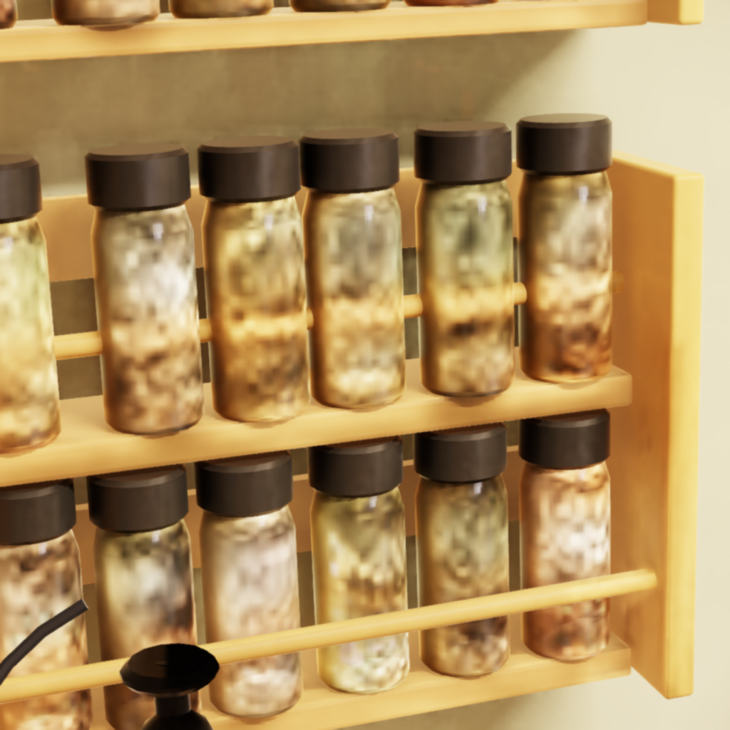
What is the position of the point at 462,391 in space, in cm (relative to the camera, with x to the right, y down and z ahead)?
(4.1, 1.1, 70.4)

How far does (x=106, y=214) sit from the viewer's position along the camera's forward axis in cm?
65.3

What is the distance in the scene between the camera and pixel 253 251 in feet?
2.171

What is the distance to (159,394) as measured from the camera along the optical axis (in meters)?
0.664

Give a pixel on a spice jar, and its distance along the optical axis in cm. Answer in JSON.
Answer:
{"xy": [547, 322], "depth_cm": 71.5}

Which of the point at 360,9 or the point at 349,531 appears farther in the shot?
the point at 349,531

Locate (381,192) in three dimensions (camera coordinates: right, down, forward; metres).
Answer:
(0.007, -0.070, 0.679)

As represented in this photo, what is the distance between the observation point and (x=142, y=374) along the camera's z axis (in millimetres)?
662

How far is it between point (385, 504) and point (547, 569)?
0.085 m

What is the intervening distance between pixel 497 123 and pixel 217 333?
0.147 meters

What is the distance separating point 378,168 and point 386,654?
211 millimetres

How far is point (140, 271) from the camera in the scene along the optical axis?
2.137ft

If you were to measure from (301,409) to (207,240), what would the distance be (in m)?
0.079

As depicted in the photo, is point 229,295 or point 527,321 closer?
point 229,295

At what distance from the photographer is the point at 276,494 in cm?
69.0

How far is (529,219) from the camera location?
0.710m

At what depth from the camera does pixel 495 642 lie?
2.428 feet

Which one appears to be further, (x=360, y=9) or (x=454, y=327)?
(x=454, y=327)
